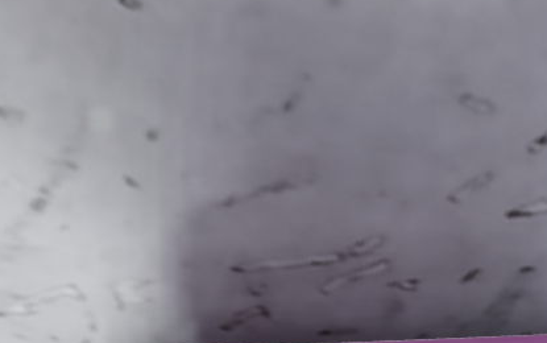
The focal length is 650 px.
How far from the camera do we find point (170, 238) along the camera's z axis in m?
0.085

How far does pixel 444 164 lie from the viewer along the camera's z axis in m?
0.077

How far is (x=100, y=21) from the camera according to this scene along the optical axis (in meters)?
0.075

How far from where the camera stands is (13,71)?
0.256 ft

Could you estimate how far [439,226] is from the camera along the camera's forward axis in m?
0.080

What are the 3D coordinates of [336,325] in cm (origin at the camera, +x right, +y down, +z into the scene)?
(0.9, 2.1, 8.9)

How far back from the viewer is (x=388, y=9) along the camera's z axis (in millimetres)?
70

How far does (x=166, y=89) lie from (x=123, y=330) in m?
0.036

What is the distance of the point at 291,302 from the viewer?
0.287ft

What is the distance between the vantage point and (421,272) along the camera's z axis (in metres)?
0.084

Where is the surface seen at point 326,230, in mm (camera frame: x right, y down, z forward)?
(7, 8, 82)

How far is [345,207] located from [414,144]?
0.012 meters

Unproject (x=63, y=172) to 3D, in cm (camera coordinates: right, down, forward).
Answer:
(-2.4, 0.1, 8.3)

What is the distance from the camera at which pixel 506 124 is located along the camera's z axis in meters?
0.074
